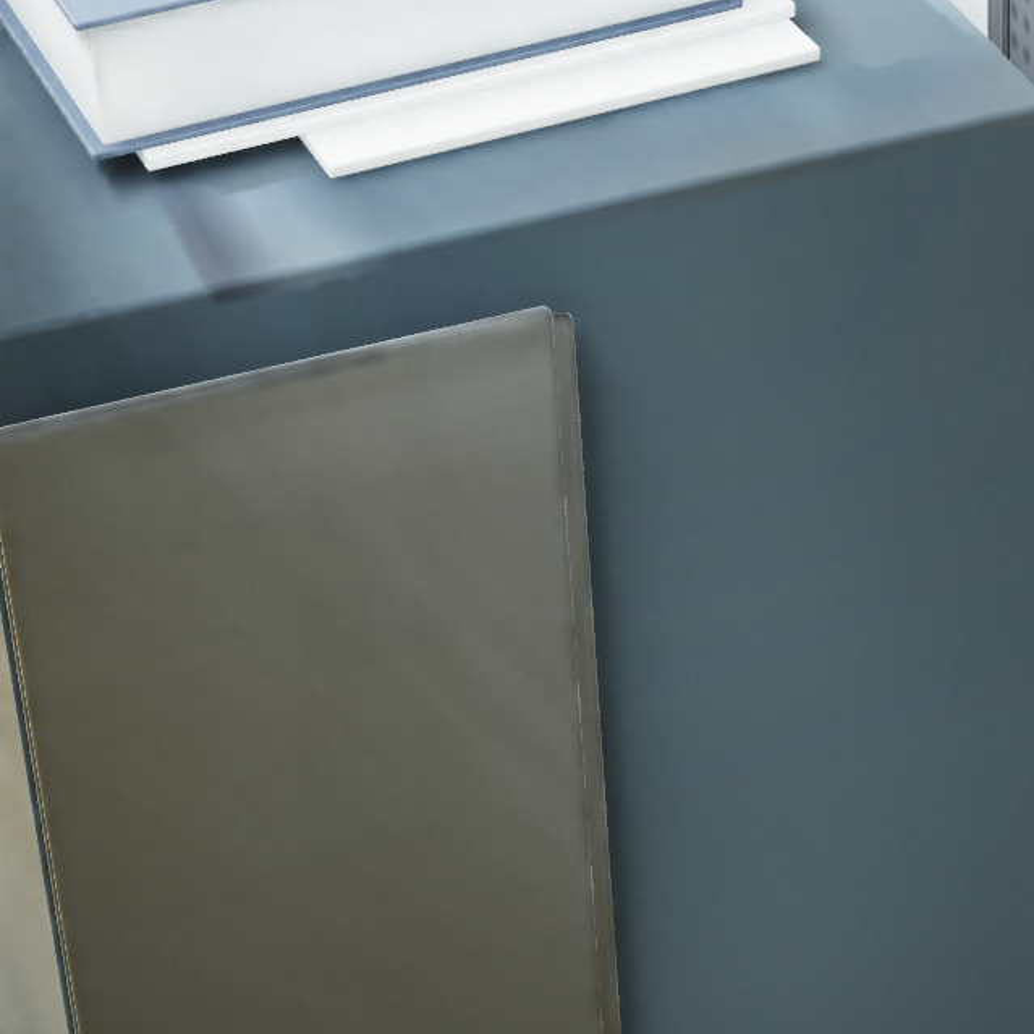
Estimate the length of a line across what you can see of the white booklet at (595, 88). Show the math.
Actual span ≈ 14.8 cm
Opposite edges: (315, 156), (808, 38)
Apparent span = √((808 − 315)² + (156 − 38)²) = 507 px
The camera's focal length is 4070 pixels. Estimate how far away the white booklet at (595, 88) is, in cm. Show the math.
Distance from the camera = focal length × actual span ÷ apparent span = 4070 × 14.8 ÷ 507 = 118.8 cm
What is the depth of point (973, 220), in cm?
114.1
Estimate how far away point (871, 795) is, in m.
1.234
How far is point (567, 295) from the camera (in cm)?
110.7
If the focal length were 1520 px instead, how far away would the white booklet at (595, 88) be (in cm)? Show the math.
Distance from the camera = focal length × actual span ÷ apparent span = 1520 × 14.8 ÷ 507 = 44.4 cm
